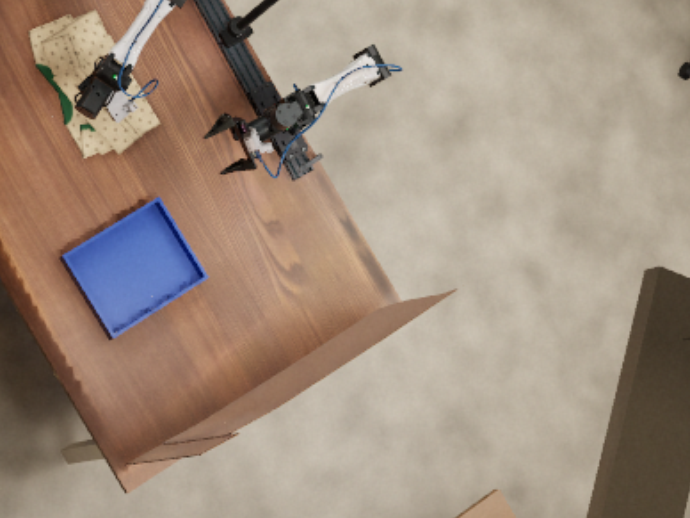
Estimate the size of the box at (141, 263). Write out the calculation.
Real span: about 29.0 cm
Edges: (85, 298), (184, 237)
Span in pixels = sqrt((184 - 85)^2 + (298 - 237)^2) = 116 px
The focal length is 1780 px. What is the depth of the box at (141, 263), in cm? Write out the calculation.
Depth = focal length * real span / span in pixels = 1780 * 29.0 / 116 = 445.0 cm
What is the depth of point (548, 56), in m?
5.65
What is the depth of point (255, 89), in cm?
444.6
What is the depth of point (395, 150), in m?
5.41
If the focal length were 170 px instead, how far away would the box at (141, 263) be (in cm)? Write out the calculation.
Depth = focal length * real span / span in pixels = 170 * 29.0 / 116 = 42.5 cm
